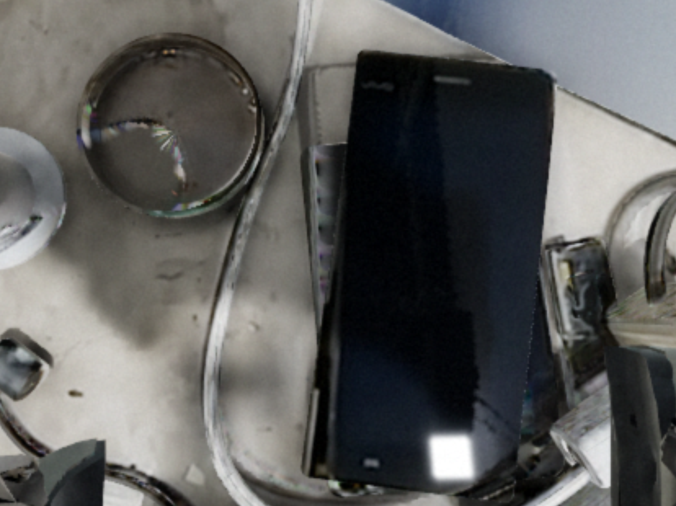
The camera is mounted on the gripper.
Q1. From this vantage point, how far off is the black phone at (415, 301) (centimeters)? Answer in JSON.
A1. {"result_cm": 16.7}

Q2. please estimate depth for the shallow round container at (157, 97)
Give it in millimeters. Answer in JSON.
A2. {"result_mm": 184}

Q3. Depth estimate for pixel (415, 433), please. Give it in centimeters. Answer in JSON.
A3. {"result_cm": 16.4}

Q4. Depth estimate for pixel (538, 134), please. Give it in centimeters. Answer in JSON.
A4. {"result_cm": 16.9}

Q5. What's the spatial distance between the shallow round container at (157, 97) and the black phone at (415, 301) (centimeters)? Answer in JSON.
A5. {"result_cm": 11.4}

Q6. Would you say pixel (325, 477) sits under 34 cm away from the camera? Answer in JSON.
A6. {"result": true}

